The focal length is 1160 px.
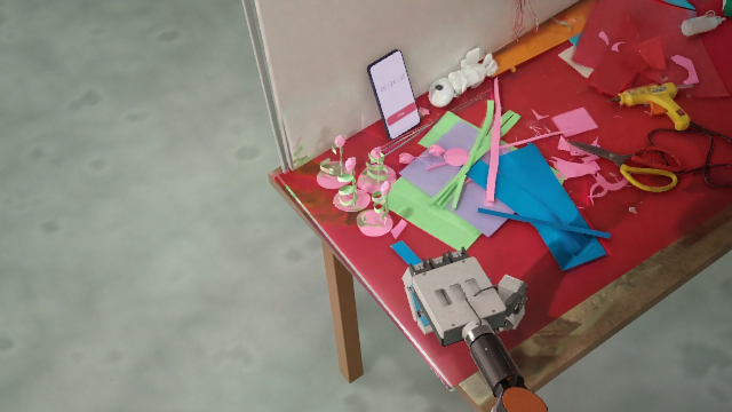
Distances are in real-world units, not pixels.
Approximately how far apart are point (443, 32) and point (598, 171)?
14.70 inches

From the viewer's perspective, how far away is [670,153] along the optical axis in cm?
203.7

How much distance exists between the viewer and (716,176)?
2015 mm

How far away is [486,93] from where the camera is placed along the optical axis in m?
2.17

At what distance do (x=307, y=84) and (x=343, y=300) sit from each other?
57.8 centimetres

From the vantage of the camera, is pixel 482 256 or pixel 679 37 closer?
pixel 482 256

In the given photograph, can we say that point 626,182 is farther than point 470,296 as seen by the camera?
Yes

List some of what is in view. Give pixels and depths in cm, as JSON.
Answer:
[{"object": "long orange strip", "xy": [533, 47], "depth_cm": 222.3}, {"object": "pink paper flower", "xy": [375, 223], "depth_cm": 199.0}, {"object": "wide blue strip", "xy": [532, 208], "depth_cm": 198.3}, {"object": "red sheet", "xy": [657, 29], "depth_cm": 223.7}, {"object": "yellow hot glue gun", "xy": [669, 89], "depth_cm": 211.4}, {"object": "green paper sheet", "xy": [459, 232], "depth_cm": 196.9}]

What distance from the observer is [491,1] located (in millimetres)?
2124

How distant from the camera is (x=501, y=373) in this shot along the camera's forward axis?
5.110 feet

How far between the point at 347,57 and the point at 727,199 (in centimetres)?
69.5

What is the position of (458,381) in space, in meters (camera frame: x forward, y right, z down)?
(1.797, 0.143, 0.272)

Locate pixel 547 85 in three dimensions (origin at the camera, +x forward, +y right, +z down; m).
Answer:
(2.169, 0.339, -0.226)

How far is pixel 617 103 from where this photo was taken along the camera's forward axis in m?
2.13

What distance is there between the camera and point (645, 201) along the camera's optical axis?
6.530ft

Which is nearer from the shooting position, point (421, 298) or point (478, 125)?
point (421, 298)

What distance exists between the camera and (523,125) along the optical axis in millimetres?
2112

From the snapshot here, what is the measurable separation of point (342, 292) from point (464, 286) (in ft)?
2.29
